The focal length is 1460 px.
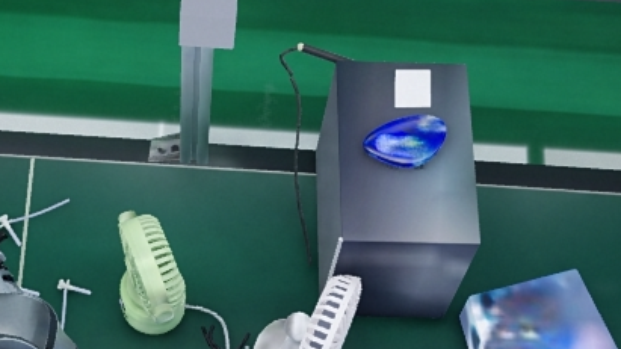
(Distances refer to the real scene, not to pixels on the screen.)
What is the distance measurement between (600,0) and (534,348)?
0.650m

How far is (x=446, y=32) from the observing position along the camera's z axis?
227.7 centimetres

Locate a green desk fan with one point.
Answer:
(145, 263)

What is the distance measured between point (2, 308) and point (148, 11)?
732 mm

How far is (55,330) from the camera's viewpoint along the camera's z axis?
5.598 feet

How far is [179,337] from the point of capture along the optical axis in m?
1.995

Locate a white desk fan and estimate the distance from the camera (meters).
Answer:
(284, 343), 1.941 meters

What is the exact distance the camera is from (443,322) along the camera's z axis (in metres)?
2.045

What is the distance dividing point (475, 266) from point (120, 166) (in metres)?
0.530

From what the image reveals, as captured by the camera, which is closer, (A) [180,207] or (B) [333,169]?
(B) [333,169]

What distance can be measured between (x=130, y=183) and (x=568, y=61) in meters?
0.706

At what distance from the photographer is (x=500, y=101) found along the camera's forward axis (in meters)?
2.228

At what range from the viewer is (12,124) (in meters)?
2.126

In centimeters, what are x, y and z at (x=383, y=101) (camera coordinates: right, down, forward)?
(9.4, -9.4, 190.8)

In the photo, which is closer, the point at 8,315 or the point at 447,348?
the point at 8,315

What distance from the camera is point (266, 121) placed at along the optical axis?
217.1 centimetres

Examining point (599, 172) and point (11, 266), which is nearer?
point (11, 266)

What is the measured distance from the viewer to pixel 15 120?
213.0 centimetres

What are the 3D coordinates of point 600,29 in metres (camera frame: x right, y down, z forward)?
(0.454, -0.227, 2.309)
